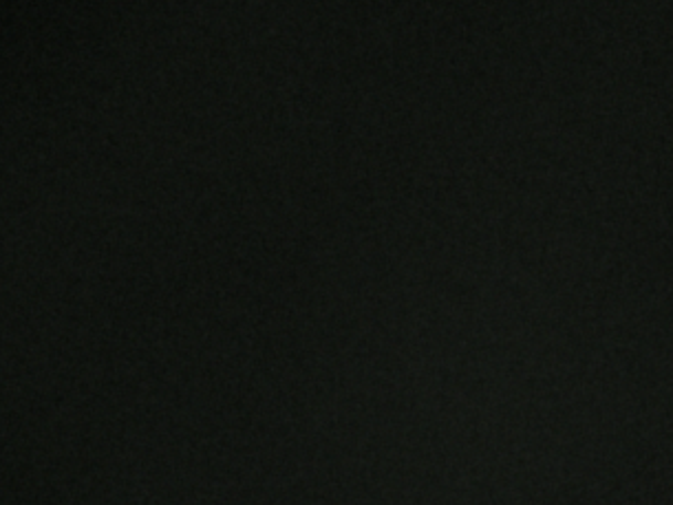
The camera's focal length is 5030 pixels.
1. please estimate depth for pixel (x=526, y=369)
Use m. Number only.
1.93
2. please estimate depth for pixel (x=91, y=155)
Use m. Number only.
2.05
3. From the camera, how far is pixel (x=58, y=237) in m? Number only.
2.04
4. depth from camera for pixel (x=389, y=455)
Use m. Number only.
1.94
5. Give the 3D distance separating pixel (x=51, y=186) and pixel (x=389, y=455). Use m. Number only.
0.20
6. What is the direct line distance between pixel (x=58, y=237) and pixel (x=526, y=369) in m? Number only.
0.22
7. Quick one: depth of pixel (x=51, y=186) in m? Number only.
2.05
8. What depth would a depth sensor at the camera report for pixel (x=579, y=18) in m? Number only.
1.98
